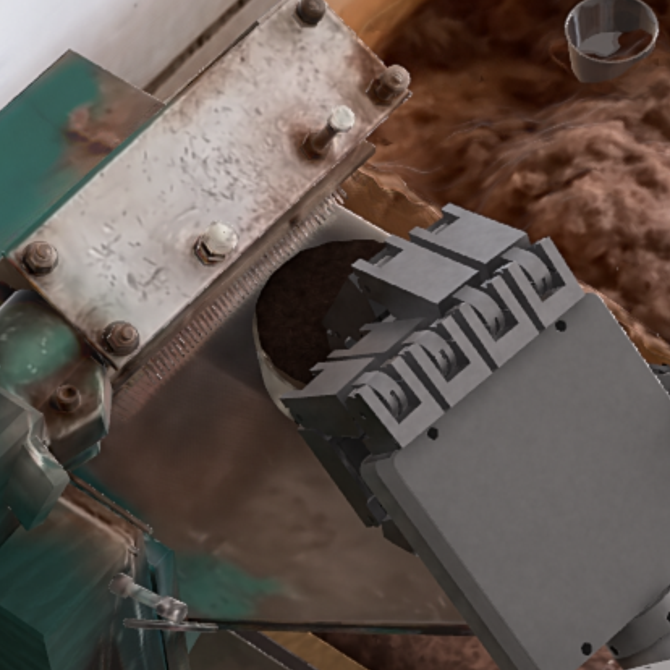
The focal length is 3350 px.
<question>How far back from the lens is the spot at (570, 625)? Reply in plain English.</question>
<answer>The depth is 4.6 ft.</answer>
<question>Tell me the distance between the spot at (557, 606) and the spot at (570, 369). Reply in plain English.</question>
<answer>It comes to 0.3 ft.</answer>
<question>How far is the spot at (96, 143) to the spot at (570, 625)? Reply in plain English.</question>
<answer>About 1.4 ft apart.</answer>
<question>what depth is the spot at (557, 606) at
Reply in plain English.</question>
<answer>Depth: 4.6 ft.</answer>
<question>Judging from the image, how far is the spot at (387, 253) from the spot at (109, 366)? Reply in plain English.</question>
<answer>Estimated: 0.4 ft.</answer>
